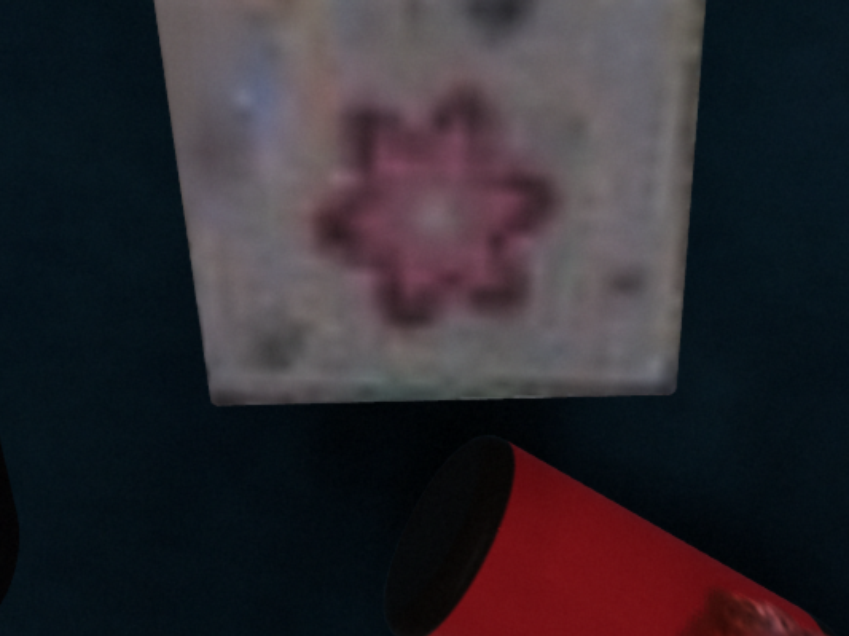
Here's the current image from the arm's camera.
The separation between the fingertips and the spot at (86, 421) measures 171 mm.
The side-to-side move that centers the gripper on the spot at (26, 260) is 102 mm left.
From the hand's current position, the spot at (19, 110) is to the left.
Measured in the wrist cam image, the spot at (19, 110)'s vertical distance from the end effector's aim line is 4 mm up.
The spot at (26, 260) sits 201 mm from the camera.
Depth-wise, along the approach, the spot at (19, 110) lies in front of the fingers by 125 mm.
